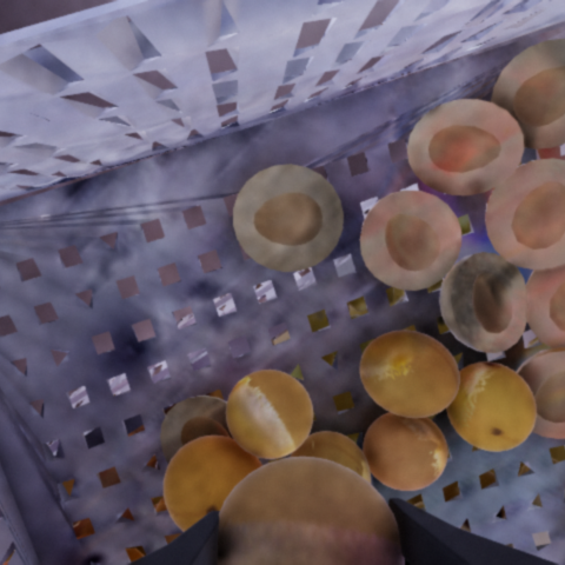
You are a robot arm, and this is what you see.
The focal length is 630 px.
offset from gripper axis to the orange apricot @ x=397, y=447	right 47 mm, down 41 mm
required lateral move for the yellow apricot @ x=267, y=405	left
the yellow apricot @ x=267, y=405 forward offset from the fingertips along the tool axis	103 mm
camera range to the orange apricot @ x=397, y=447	283 mm
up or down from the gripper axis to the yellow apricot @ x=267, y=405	down
